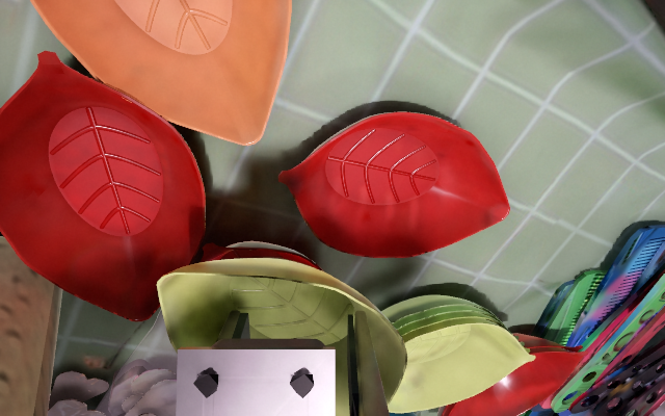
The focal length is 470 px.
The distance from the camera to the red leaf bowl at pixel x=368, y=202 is 23.2 centimetres.
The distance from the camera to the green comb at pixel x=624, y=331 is 32.3 centimetres.
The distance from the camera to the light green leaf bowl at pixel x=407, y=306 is 26.4 centimetres.
